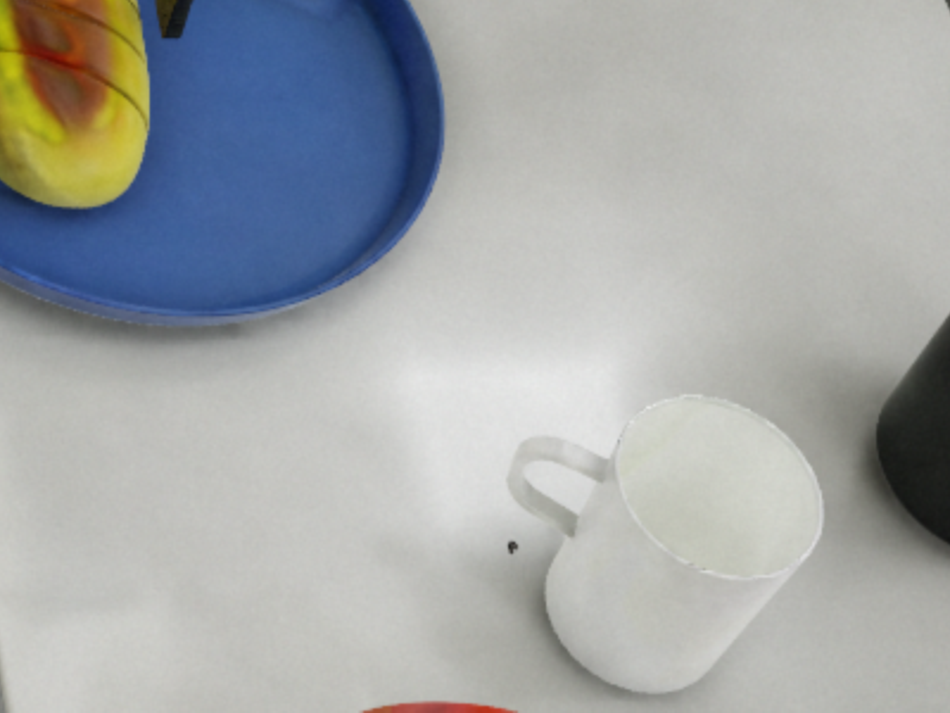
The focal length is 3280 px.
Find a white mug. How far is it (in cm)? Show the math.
Pixel: (756, 512)
Edges: (546, 582), (821, 494)
Apparent size = sqrt((821 - 546)^2 + (582 - 494)^2) = 289 px
Actual size ≈ 10.0 cm
Depth = focal length * actual size / apparent size = 3280 * 10.0 / 289 = 113.5 cm
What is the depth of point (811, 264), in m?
1.266
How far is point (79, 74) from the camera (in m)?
1.186
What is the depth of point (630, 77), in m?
1.306
